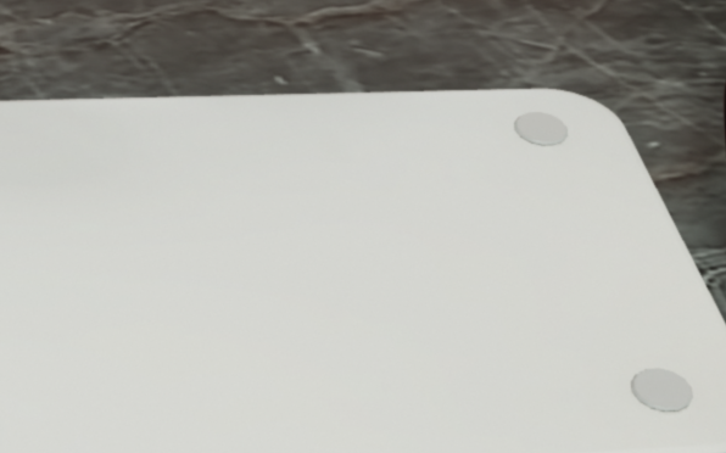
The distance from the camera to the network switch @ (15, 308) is 10 in.
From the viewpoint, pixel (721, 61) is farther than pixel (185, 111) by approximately 3 in.
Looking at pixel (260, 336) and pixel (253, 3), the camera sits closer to pixel (260, 336).
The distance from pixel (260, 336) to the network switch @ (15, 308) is 1 in.
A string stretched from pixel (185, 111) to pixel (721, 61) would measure 4 in.
